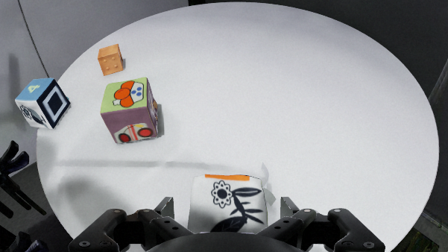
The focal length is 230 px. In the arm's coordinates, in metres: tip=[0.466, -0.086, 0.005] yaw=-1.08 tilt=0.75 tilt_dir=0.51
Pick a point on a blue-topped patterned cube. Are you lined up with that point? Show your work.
Blue-topped patterned cube: at (48, 95)
Going straight down, the gripper lands at: (228, 214)
Error right in the picture ~ -0.359 m
Error up in the picture ~ 0.208 m
Picture right, in the arm's axes = (cos(yaw), sin(yaw)) = (cos(-1.08), sin(-1.08)) = (0.471, -0.882)
Picture up, in the arm's axes = (-sin(yaw), cos(yaw)) = (0.882, 0.471)
Move = error right * picture right + error up * picture up = -0.359 * (0.471, -0.882) + 0.208 * (0.882, 0.471) = (0.014, 0.415) m
Goal = tip + move = (0.466, -0.086) + (0.014, 0.415) = (0.480, 0.329) m
Distance to move = sqrt(0.014**2 + 0.415**2) = 0.415 m
Lined up (within 0.02 m)? 0.415 >= 0.02, so no
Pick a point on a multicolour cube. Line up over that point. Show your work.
Multicolour cube: at (127, 118)
Going straight down, the gripper lands at: (228, 214)
Error right in the picture ~ -0.152 m
Error up in the picture ~ 0.149 m
Picture right, in the arm's axes = (cos(yaw), sin(yaw)) = (cos(-1.08), sin(-1.08)) = (0.471, -0.882)
Picture up, in the arm's axes = (-sin(yaw), cos(yaw)) = (0.882, 0.471)
Move = error right * picture right + error up * picture up = -0.152 * (0.471, -0.882) + 0.149 * (0.882, 0.471) = (0.060, 0.204) m
Goal = tip + move = (0.466, -0.086) + (0.060, 0.204) = (0.526, 0.118) m
Distance to move = sqrt(0.060**2 + 0.204**2) = 0.213 m
Lined up before moving (within 0.02 m)? 0.213 >= 0.02, so no
